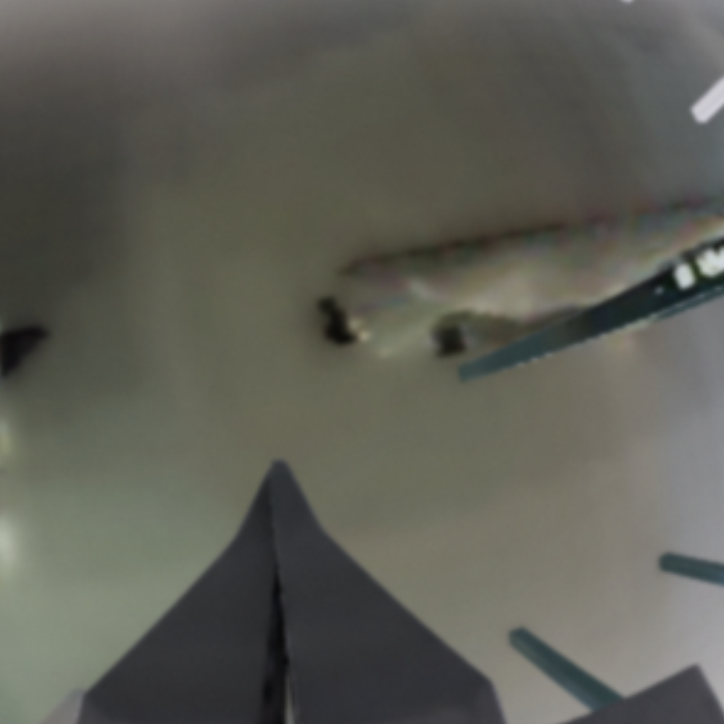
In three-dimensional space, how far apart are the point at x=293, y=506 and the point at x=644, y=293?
about 36.5cm
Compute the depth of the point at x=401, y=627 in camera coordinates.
about 5.2cm
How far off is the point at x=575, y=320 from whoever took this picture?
about 45.4cm
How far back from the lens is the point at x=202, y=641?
about 5.1cm
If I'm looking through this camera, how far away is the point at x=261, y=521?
about 8.3cm
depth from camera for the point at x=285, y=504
about 8.5cm
